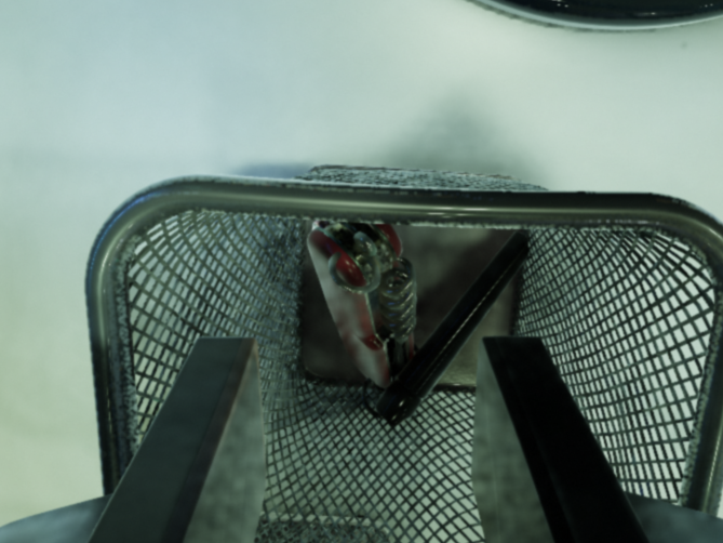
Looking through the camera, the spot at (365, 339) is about 165 millimeters away.
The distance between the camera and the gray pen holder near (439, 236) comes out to 90 millimeters.
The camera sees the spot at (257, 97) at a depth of 197 millimeters.
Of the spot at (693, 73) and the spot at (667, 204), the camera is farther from the spot at (693, 73).
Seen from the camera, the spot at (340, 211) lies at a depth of 90 millimeters.
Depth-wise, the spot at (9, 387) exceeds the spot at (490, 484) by 162 millimeters.
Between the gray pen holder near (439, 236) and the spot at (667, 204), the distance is 31 millimeters.
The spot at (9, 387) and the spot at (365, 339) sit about 143 millimeters from each other.
